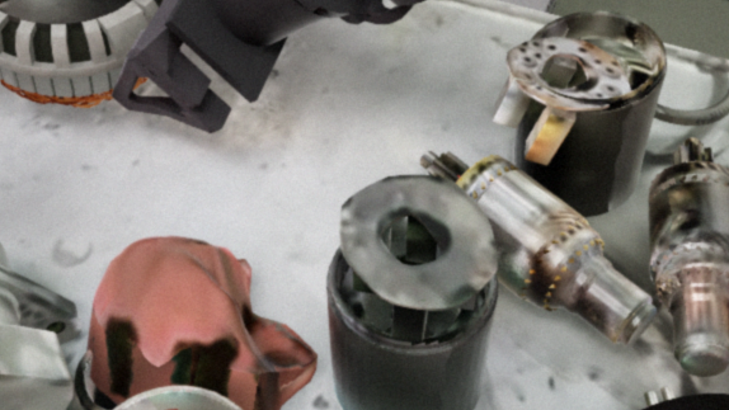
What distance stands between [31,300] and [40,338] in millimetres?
65

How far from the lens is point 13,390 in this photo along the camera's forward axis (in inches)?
16.80

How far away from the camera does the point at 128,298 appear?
1.640ft

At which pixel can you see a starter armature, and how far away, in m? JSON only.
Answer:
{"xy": [687, 278], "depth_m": 0.514}

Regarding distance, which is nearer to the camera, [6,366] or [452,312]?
[6,366]

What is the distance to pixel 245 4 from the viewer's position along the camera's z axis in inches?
20.91

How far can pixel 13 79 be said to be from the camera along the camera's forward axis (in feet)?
1.928

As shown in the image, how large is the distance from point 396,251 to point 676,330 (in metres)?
0.149

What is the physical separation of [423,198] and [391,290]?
46 millimetres

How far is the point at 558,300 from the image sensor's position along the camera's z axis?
1.717 feet

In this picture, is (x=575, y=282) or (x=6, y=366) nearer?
(x=6, y=366)

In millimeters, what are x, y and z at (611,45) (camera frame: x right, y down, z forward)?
(142, -92, 577)

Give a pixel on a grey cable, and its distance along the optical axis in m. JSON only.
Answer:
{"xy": [725, 108], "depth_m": 0.617}

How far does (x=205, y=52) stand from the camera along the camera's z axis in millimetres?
535

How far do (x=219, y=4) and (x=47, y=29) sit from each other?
0.333ft

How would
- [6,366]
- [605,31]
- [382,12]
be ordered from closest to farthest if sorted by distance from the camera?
[6,366]
[382,12]
[605,31]

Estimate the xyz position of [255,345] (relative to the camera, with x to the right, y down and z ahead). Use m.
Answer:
(-0.056, 0.073, 0.517)

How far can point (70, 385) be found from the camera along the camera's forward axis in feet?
1.452

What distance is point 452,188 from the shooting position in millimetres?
441
